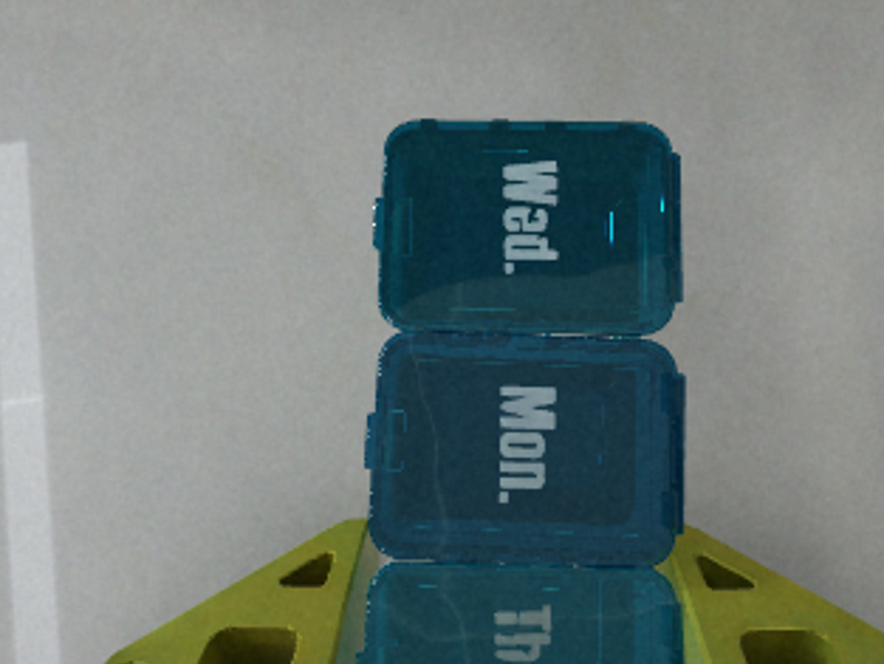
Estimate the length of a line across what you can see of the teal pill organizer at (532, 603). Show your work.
Actual size ≈ 4.1 cm
Edge pixels: (367, 429), (685, 429)
Apparent size = 685 - 367 = 318 px
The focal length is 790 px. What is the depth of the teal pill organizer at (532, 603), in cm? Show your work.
Depth = focal length × actual size / apparent size = 790 × 4.1 / 318 = 10.2 cm
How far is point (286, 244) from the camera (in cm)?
15.9
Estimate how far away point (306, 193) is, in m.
0.161
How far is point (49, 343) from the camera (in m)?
0.154
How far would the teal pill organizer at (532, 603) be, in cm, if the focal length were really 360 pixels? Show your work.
Depth = focal length × actual size / apparent size = 360 × 4.1 / 318 = 4.6 cm
